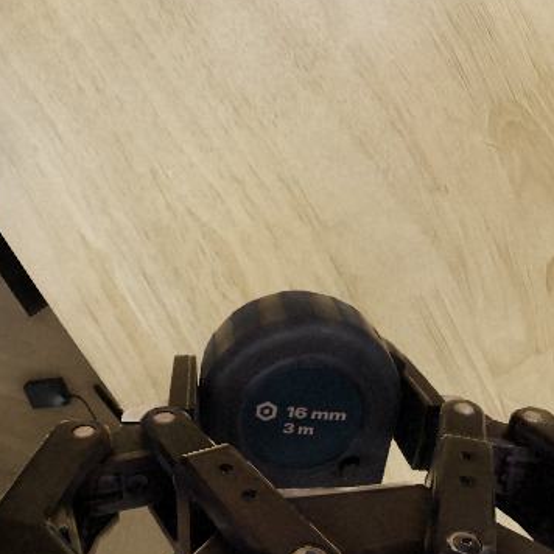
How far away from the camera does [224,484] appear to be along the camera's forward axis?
8.5 centimetres

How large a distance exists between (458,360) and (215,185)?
0.523 ft

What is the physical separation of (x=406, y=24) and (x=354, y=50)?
32 mm

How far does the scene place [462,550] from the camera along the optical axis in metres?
0.07

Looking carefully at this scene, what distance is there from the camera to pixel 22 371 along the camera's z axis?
3.076ft

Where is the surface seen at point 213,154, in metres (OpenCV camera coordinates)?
(-0.028, -0.058, 0.242)

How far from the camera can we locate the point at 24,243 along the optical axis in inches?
9.45

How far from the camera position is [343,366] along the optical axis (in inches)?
5.44

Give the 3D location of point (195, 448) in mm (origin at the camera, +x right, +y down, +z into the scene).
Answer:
(-16, 35, 103)

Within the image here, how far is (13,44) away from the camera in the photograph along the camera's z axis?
21.8 cm

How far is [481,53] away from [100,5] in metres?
0.19

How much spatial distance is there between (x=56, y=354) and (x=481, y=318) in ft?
2.83

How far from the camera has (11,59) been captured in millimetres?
220

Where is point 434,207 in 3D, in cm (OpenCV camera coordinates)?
(8.0, -3.6, 25.8)

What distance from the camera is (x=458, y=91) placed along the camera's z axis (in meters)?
0.25

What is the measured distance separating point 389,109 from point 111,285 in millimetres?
162

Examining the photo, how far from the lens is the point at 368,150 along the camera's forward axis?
0.25 m

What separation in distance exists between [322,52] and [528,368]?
0.21 meters
